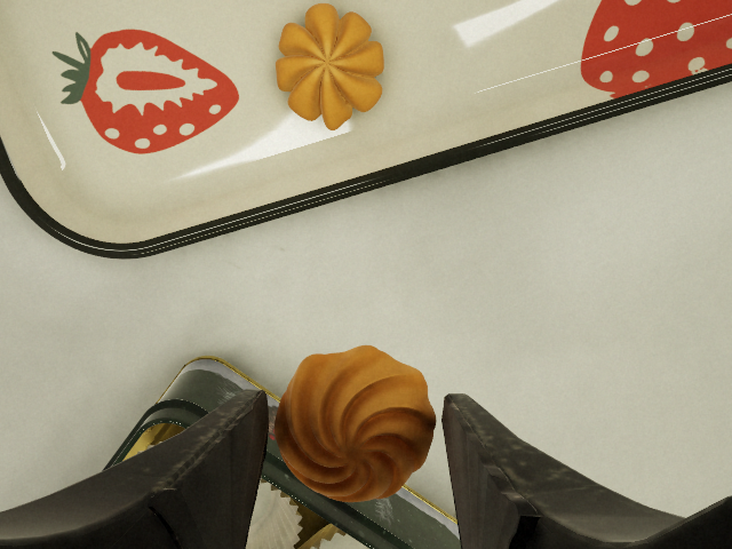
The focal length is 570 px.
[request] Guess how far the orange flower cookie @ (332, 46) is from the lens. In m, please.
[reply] 0.208 m
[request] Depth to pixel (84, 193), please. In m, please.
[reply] 0.237 m
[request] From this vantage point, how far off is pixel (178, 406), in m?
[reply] 0.215 m
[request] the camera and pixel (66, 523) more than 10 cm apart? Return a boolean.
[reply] false
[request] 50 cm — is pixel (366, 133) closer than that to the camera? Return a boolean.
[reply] true
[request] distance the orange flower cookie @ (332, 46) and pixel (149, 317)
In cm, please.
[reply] 14.2 cm
